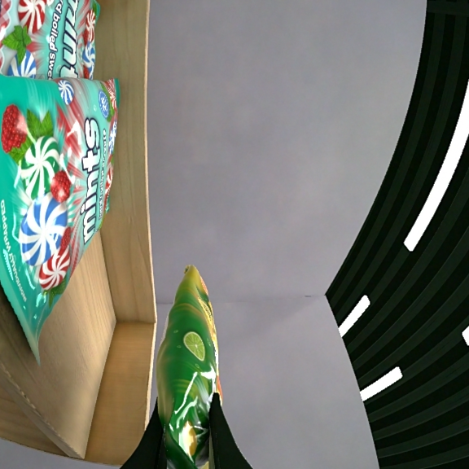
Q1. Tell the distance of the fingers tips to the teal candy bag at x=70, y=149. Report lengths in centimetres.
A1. The teal candy bag at x=70, y=149 is 13.5 cm away.

